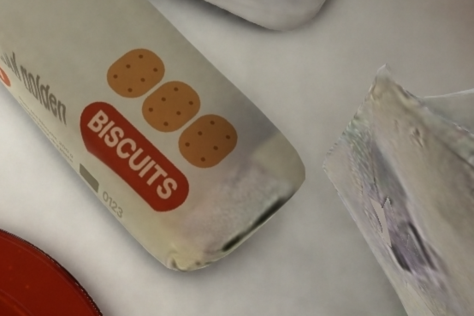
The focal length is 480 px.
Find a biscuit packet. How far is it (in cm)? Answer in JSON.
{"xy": [139, 113], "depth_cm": 26.5}
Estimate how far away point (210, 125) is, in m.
0.27
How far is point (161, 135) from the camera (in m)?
0.26
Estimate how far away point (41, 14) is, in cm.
28.1
